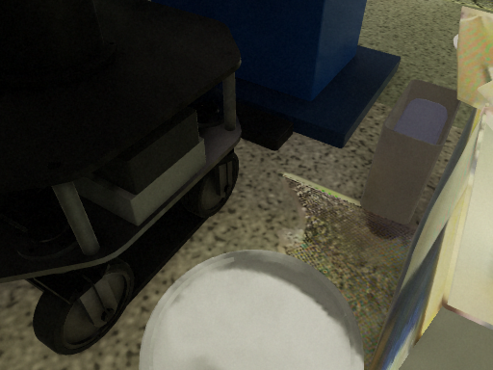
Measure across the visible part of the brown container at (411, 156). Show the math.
True span ≈ 33.7 cm
Edge pixels: (380, 214), (434, 83)
Span in pixels = √((434 - 380)² + (214 - 83)²) = 142 px
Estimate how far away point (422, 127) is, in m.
0.817
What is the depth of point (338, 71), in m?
1.299
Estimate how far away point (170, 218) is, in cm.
84.0
